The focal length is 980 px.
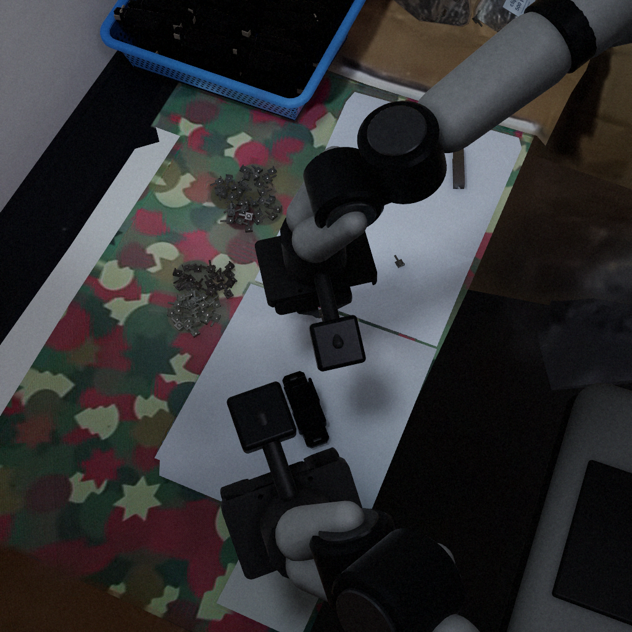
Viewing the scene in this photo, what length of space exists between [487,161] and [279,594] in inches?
20.38

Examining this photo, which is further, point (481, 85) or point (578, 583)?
point (578, 583)

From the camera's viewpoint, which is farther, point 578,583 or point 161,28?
point 578,583

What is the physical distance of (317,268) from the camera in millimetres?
848

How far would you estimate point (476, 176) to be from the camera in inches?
42.30

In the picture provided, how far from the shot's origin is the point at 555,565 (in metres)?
1.304

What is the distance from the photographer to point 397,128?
0.748 meters

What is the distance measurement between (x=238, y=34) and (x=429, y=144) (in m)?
0.436

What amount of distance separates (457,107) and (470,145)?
0.349 m

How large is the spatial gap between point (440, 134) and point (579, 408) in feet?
2.551

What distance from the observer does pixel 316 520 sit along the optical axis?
655mm

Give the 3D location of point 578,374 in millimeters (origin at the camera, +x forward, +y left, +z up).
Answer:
(1597, -428, -96)

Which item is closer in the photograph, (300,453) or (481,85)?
(481,85)

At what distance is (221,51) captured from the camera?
1.080 m

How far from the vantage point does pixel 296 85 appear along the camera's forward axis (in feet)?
3.670

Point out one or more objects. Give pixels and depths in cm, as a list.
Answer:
- blue basket [264,99]: 107.1 cm

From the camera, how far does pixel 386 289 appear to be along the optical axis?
3.328 ft

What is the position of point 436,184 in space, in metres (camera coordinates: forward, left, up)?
(0.777, -0.095, 0.104)
